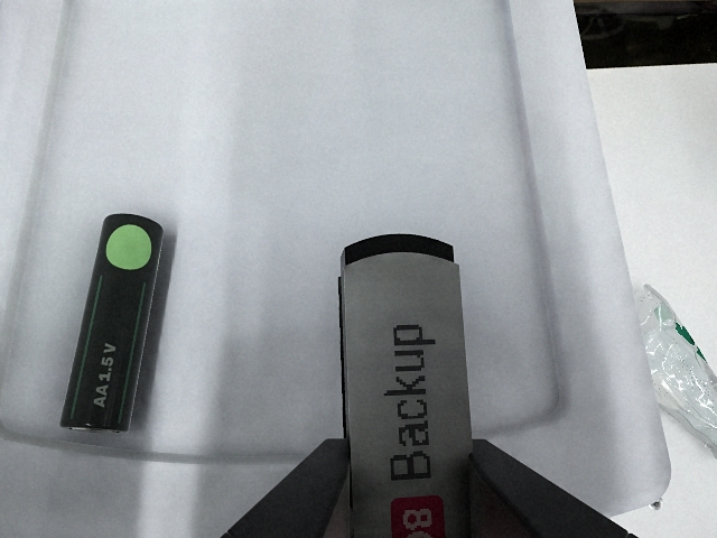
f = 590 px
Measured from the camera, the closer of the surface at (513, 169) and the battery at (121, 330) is the battery at (121, 330).
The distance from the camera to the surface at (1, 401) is 5.6 in.
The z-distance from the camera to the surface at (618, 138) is 14.5 in.
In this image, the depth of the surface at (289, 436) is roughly 5.5 in.
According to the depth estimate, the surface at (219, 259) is 6.1 in from the camera.
